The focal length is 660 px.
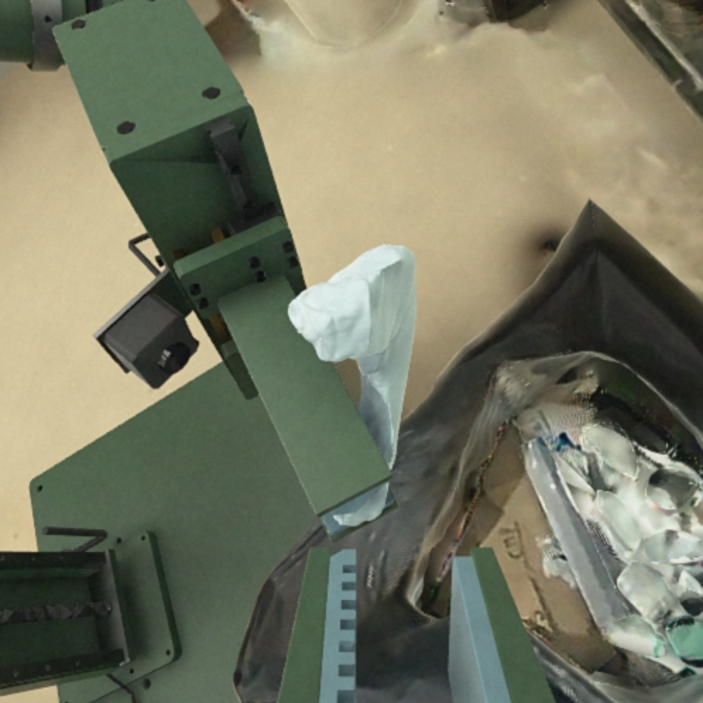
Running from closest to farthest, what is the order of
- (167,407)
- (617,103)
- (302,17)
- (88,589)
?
(88,589) → (167,407) → (617,103) → (302,17)

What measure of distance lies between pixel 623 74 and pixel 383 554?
94.1 cm

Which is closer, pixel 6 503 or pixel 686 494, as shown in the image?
pixel 686 494

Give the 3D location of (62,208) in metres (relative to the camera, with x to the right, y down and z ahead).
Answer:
(-0.703, -0.351, 1.614)

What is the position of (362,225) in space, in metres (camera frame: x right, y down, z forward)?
(0.020, -0.236, 1.224)

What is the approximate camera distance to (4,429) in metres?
1.48

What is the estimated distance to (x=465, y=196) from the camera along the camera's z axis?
114.7 cm

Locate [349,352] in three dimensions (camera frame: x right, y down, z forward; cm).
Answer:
(0.0, 0.0, 16.3)

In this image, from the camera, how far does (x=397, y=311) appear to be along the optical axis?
0.19 meters

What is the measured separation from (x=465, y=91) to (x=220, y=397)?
2.379 ft

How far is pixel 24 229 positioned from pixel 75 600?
3.668 feet

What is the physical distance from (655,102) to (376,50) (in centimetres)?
56.4

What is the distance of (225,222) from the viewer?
0.21 m

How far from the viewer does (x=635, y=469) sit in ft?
2.02

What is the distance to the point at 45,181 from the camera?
5.491ft

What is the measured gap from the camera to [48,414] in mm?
1438

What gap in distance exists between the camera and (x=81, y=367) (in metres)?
1.44

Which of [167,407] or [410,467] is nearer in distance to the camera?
[410,467]

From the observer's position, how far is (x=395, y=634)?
50.9 centimetres

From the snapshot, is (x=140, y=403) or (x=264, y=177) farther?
(x=140, y=403)

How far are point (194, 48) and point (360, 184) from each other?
1.08 m

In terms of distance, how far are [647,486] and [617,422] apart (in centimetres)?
6.8

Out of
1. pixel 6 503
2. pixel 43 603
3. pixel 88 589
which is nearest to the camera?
pixel 43 603
